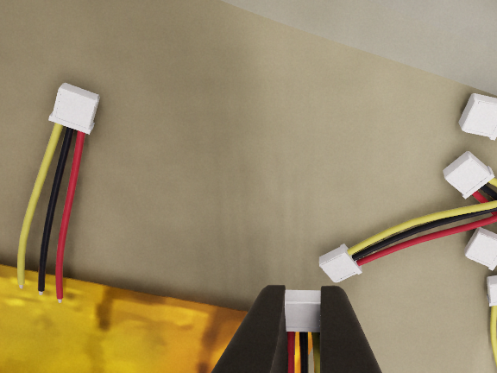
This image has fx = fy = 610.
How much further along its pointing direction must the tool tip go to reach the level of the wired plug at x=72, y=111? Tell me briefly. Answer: Around 25 mm forward.
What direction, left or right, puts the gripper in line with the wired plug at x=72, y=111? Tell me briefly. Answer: From what I can see, left.
